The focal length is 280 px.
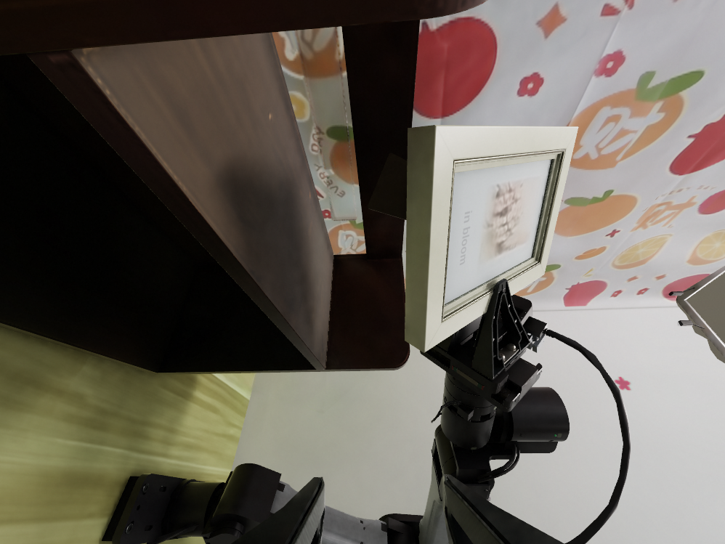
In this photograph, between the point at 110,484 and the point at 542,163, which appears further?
the point at 110,484

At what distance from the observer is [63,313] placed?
29.7 cm

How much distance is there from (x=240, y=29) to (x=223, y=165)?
92mm

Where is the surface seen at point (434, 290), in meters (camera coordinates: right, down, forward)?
(0.047, 0.012, 0.183)

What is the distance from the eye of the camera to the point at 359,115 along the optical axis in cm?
28.0

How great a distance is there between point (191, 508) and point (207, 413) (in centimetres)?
17.0

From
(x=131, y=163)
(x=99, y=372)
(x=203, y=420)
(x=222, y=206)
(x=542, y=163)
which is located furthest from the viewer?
(x=203, y=420)

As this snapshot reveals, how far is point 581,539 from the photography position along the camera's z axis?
212 millimetres

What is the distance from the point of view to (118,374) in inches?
14.53

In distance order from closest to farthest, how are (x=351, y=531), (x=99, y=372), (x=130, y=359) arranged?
1. (x=99, y=372)
2. (x=130, y=359)
3. (x=351, y=531)

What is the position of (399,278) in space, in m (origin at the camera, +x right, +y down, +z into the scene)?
(0.062, 0.010, 0.468)

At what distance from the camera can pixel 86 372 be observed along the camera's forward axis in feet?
1.080

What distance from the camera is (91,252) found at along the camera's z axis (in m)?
0.328

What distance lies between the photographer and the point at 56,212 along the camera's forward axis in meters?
0.294

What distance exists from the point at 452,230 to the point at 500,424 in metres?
0.259

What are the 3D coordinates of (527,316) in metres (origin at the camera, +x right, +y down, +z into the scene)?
(0.186, 0.049, 0.314)

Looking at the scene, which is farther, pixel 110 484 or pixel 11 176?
pixel 110 484

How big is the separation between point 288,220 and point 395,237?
0.709ft

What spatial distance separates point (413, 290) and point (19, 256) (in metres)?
0.357

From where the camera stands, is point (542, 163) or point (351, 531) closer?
point (542, 163)

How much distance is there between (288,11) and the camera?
71mm

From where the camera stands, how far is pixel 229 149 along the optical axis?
0.533 feet

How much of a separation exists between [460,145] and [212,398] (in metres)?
0.627
